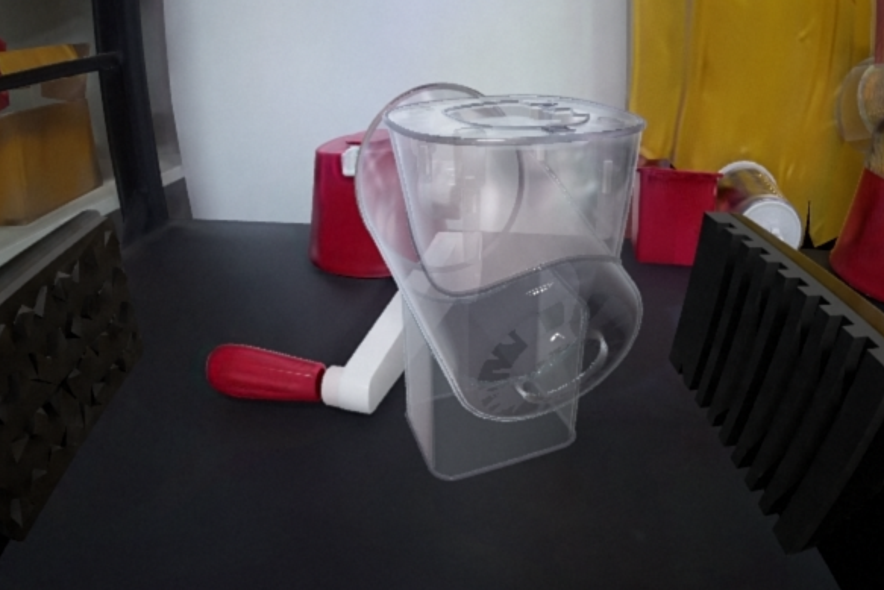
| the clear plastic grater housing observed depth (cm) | 14.2 |
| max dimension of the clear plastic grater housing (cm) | 15.1 |
